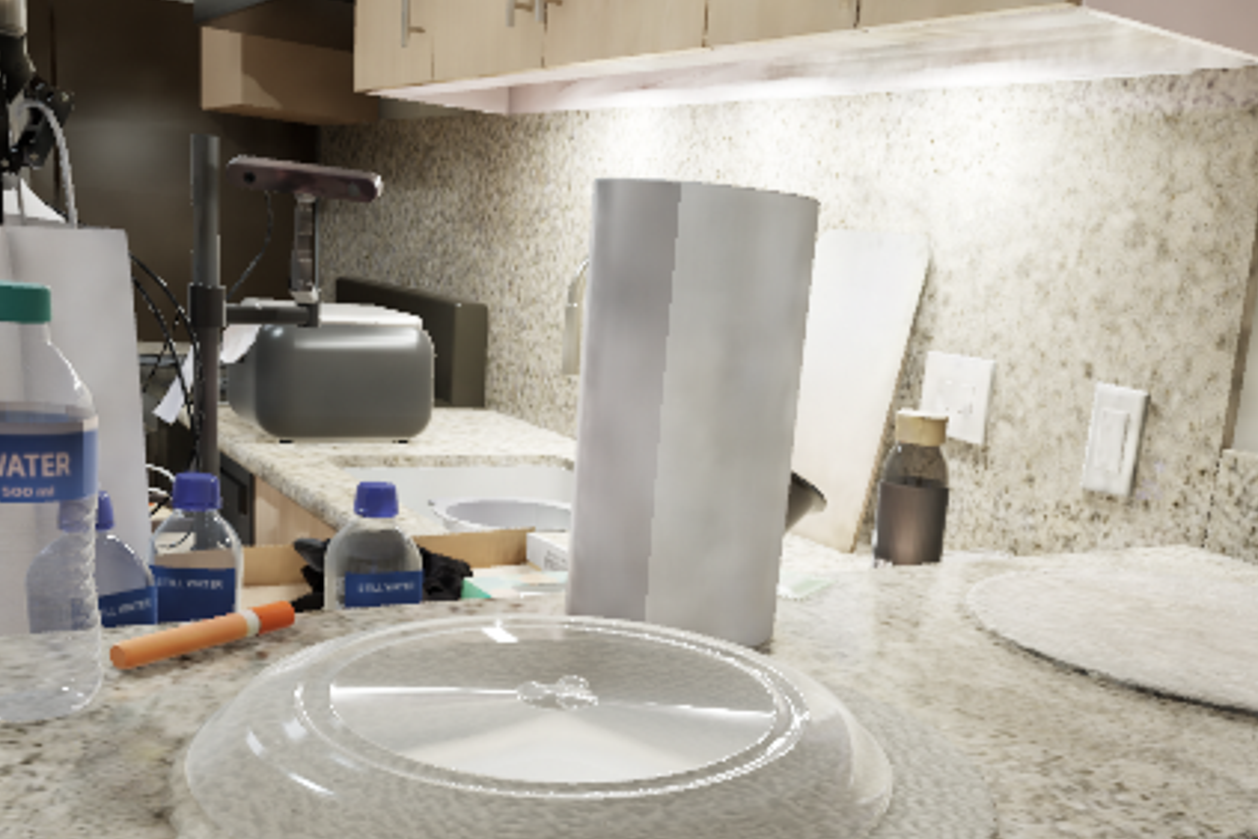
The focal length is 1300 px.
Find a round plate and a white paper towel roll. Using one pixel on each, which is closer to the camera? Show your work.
Round plate: at (426, 769), depth ≈ 53.1 cm
White paper towel roll: at (688, 254), depth ≈ 75.3 cm
Comparison: 53.1 < 75.3
Answer: round plate
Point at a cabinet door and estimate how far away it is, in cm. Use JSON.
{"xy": [620, 4], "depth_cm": 161.0}
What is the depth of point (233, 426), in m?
2.19
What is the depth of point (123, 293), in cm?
86.5
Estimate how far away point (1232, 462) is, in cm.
129.4
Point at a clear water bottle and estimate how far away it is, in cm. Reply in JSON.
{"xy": [25, 548], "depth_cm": 58.7}
